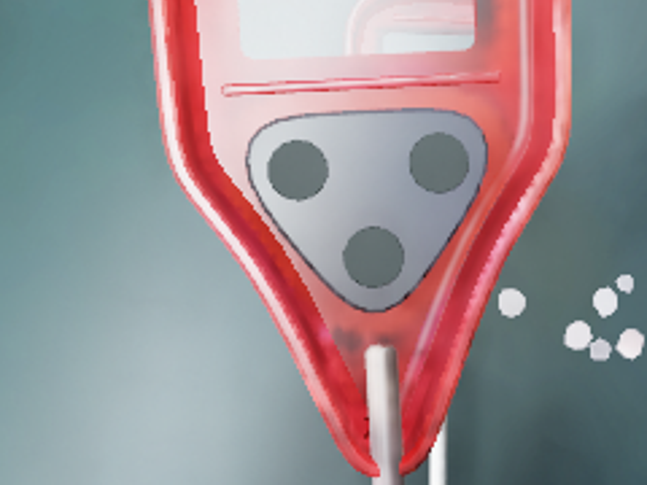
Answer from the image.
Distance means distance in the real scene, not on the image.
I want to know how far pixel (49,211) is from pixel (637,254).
~12.8 centimetres
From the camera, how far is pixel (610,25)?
~24.3 centimetres
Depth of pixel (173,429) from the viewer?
~23.3 centimetres
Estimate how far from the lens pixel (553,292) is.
~23.8 centimetres
